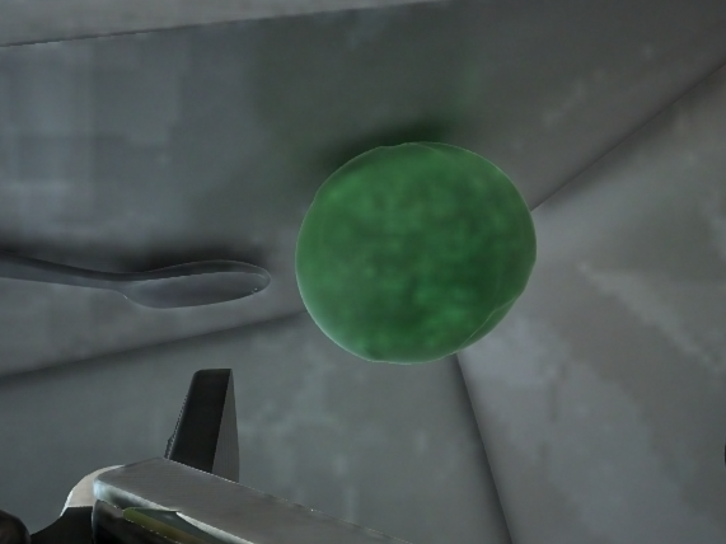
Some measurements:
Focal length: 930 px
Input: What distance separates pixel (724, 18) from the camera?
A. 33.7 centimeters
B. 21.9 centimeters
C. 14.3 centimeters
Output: B. 21.9 centimeters
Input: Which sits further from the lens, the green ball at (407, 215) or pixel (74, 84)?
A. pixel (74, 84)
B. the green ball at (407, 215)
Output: B. the green ball at (407, 215)
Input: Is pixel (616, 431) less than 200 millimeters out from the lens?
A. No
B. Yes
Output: A. No
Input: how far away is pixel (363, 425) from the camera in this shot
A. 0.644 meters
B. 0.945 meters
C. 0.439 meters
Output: C. 0.439 meters
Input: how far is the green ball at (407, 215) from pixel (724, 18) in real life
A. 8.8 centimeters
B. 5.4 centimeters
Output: A. 8.8 centimeters
